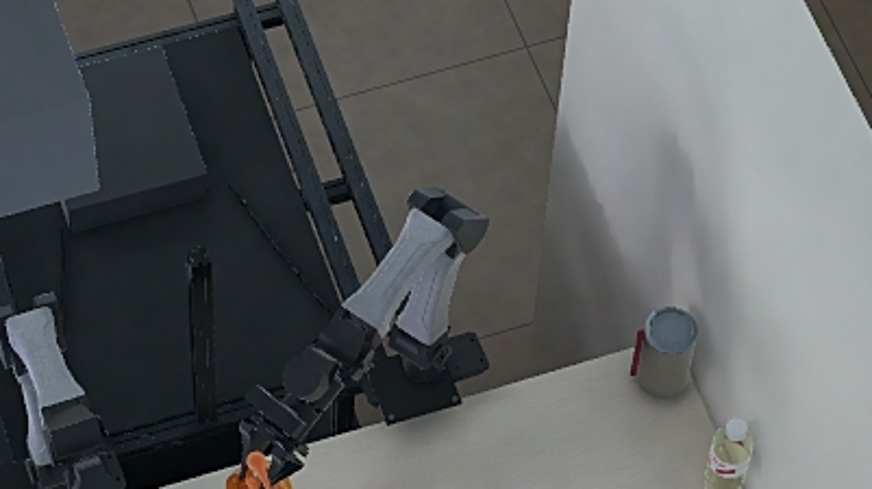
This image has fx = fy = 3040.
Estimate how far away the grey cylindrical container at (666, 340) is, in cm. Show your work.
Real span ~ 9.3 cm
Opposite edges: (635, 346), (691, 357)
Apparent span = sqrt((691 - 635)**2 + (357 - 346)**2) = 57 px
Depth = focal length * real span / apparent span = 3040 * 9.3 / 57 = 496.0 cm
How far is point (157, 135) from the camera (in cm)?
487.3
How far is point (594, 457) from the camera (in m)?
4.69
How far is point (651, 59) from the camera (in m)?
4.52
